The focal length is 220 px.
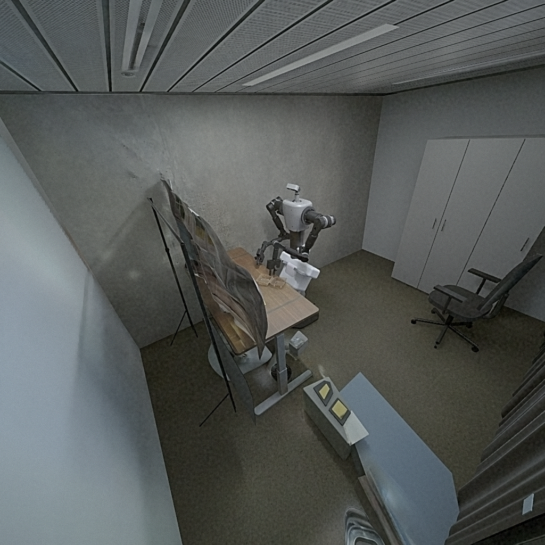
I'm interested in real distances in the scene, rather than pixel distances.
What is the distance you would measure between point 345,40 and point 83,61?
118.3 cm

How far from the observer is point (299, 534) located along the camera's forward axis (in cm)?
135.8

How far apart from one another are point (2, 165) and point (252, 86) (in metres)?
1.784

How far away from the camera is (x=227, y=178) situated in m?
2.432

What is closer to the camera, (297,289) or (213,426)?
(213,426)

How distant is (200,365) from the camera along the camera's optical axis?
2412 mm

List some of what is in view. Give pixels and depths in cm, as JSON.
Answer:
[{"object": "four-sided yellow-topped block", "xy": [337, 405], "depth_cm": 166.8}]

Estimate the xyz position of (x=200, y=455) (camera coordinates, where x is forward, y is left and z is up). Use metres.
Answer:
(1.730, 0.565, -1.432)

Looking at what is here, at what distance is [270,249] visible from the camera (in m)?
3.149

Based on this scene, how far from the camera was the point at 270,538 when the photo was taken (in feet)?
4.434

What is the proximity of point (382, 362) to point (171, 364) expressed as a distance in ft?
7.469

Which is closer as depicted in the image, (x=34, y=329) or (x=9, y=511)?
(x=9, y=511)

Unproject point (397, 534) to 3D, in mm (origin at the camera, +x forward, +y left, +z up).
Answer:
(1212, -687, -1438)

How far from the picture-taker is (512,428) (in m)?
1.344

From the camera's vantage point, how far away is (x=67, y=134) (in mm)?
1658

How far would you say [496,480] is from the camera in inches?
43.15

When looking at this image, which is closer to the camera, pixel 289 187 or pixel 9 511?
pixel 9 511

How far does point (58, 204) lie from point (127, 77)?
1163 mm
